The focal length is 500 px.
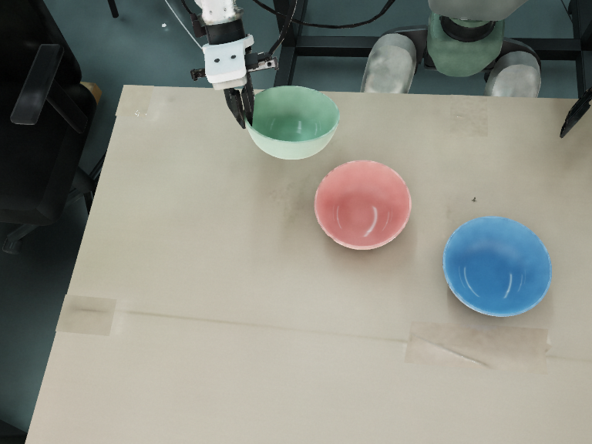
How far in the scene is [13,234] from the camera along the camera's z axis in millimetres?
1599

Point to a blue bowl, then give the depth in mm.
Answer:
(501, 258), 705 mm

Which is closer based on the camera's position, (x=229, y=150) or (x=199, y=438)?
(x=199, y=438)

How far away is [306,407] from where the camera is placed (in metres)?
0.668

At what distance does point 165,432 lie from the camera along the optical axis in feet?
2.217

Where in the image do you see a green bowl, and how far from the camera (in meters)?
[284, 126], 0.760 meters

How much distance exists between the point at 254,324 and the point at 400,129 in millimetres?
379

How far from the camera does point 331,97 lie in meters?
0.841

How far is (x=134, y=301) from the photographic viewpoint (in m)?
0.748

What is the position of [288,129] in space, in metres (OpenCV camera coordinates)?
(-0.011, -0.140, 0.758)

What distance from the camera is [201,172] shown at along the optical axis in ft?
2.679

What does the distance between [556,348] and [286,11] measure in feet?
4.205

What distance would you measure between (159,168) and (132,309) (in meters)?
0.234

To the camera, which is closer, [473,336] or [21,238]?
[473,336]

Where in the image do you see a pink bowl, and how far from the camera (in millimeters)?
(364, 200), 761 millimeters

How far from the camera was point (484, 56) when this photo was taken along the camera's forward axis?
36.40 inches

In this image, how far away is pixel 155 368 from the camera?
709 mm

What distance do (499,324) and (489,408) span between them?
11.0 cm

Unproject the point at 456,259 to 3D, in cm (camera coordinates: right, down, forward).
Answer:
(22.3, 5.2, 70.5)

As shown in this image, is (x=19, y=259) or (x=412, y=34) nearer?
(x=412, y=34)
